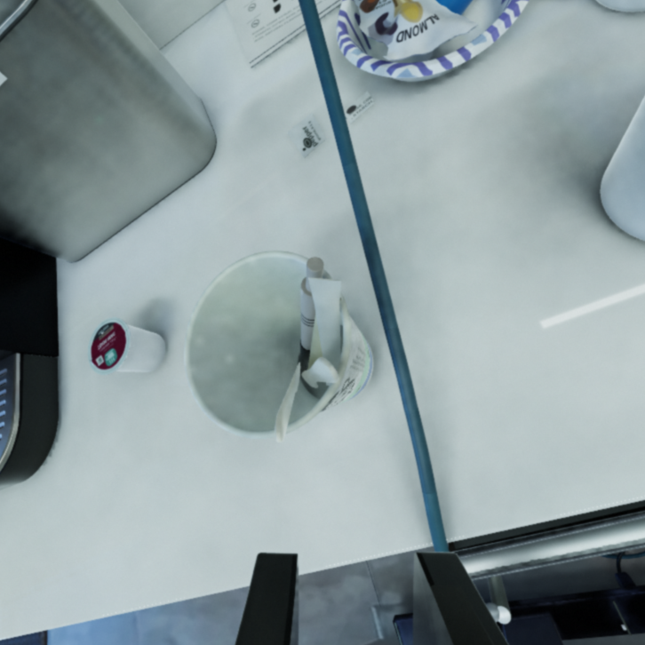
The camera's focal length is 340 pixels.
Input: Out of the pouch at 386,15 and the blue cable at 431,487, which is closer in?
Output: the blue cable
Input: How far does the white coffee pod at 128,353 lie from the point of view of this shot?
Output: 0.283 m
Input: Who's farther from the camera here, the drip tray at 41,386 or the spot at pixel 480,58?
Output: the drip tray at 41,386
Input: How far is the spot at pixel 432,17 from me, looking through this camera?
Output: 0.247 m
Input: What distance separates the pouch at 386,15 from the drip tray at 41,386?
Output: 0.465 m
Input: Judging by depth only, is the spot at pixel 610,4 nearer to the viewer than the spot at pixel 87,524?
Output: yes
Input: Estimate the camera's range to the spot at pixel 7,230.
Output: 0.335 m
Input: Is the separation between the spot at pixel 371,30 and the camera under 0.12 m?
Output: no
